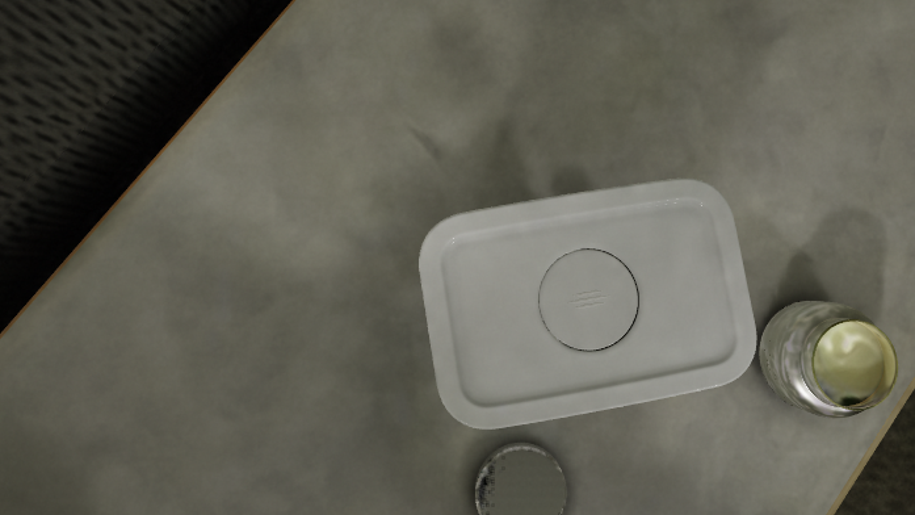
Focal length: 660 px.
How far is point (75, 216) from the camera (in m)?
0.574
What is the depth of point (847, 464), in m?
0.486
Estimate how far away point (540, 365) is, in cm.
32.2
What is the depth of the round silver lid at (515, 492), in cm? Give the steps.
Physical span ≈ 6.4 cm
Opposite edges: (475, 492), (566, 492)
Apparent span = 566 - 475 = 91 px
Depth = focal length * physical span / apparent span = 660 * 6.4 / 91 = 46.4 cm
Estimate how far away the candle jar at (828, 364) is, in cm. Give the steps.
Physical span ≈ 7.8 cm
Opposite edges: (828, 302), (828, 417)
Apparent span = 417 - 302 = 115 px
Depth = focal length * physical span / apparent span = 660 * 7.8 / 115 = 44.8 cm
